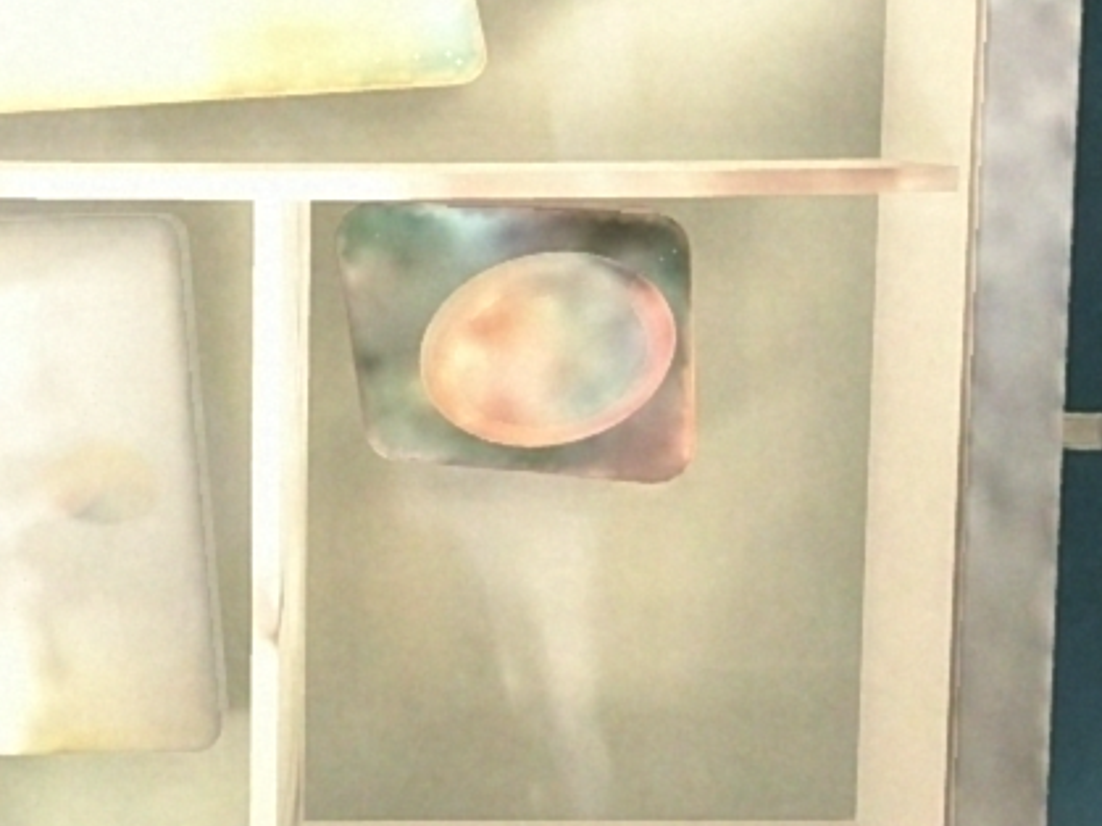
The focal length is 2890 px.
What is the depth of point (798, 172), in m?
0.200
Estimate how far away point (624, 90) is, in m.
0.238
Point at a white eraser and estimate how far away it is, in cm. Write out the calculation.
Location: (30, 314)
Endpoints: (37, 213), (83, 754)
Size in the image = √((83 - 37)² + (754 - 213)²) = 543 px
Actual size ≈ 4.3 cm
Depth = focal length × actual size / size in the image = 2890 × 4.3 / 543 = 22.9 cm
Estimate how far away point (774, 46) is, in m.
0.238
